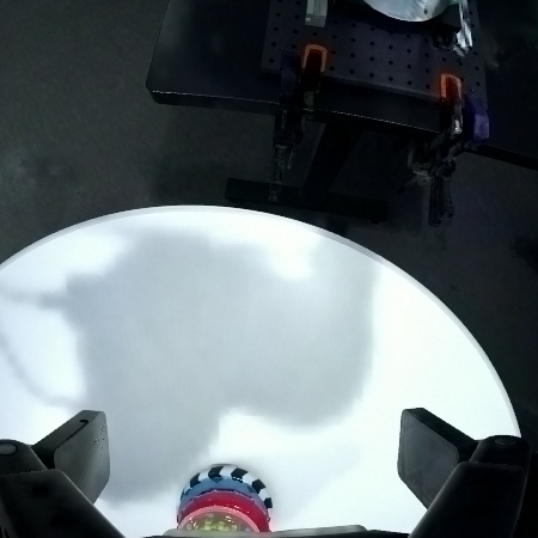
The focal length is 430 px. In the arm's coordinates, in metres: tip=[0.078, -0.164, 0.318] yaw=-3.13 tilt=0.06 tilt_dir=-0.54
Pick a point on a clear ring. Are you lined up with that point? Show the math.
Clear ring: pixel (202, 514)
Where the gripper would land: (257, 340)
Gap right in the image ≈ -0.049 m
Gap up in the image ≈ -0.158 m
Image right, in the arm's axes = (cos(yaw), sin(yaw)) = (cos(-3.13), sin(-3.13)) = (-1.000, -0.012)
Image up, in the arm's axes = (-sin(yaw), cos(yaw)) = (0.012, -1.000)
Move = gap right · image right + gap up · image up = -0.049 · (-1.000, -0.012) + (-0.158) · (0.012, -1.000) = (0.047, 0.159) m
New position = tip + move = (0.078, -0.164) + (0.047, 0.159) = (0.125, -0.005) m
Length of the move = √(0.047² + 0.159²) = 0.166 m
Lined up (within 0.02 m)? 0.166 ≥ 0.02, so no
